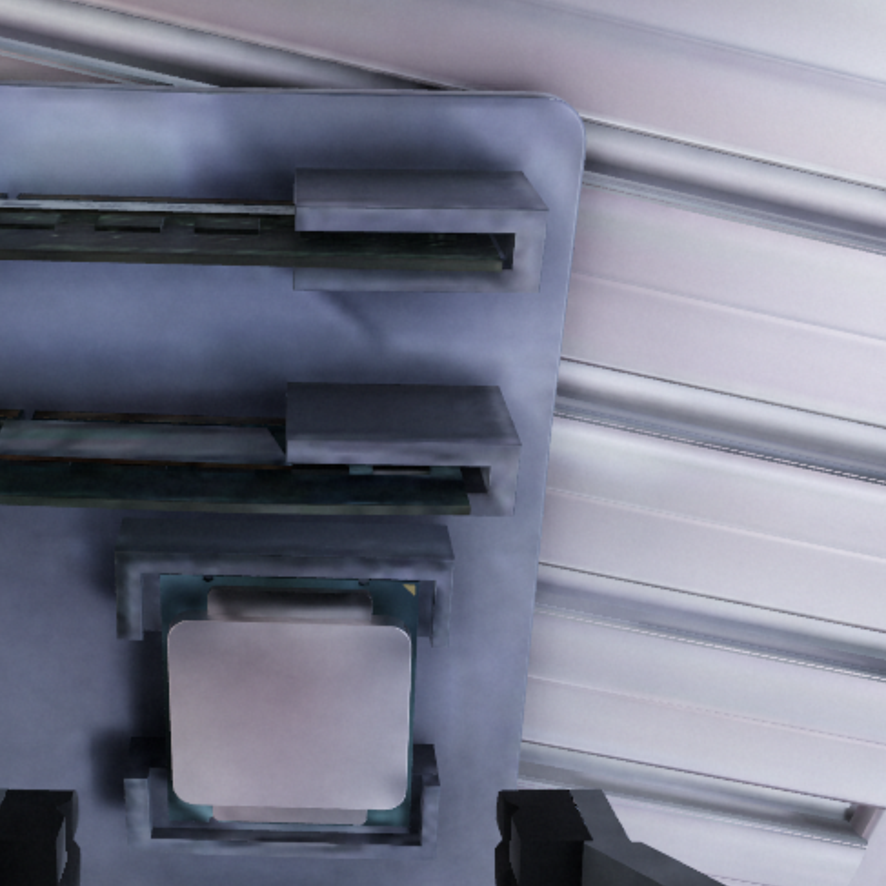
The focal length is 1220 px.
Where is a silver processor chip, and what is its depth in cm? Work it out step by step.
Pixel: (324, 695)
Endpoints: (163, 697), (414, 703)
Size in pixels = sqrt((414 - 163)**2 + (703 - 697)**2) = 251 px
Physical size ~ 4.4 cm
Distance = focal length * physical size / size in pixels = 1220 * 4.4 / 251 = 21.4 cm
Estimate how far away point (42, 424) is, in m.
0.198
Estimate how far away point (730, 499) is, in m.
0.220
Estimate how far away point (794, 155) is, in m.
0.195
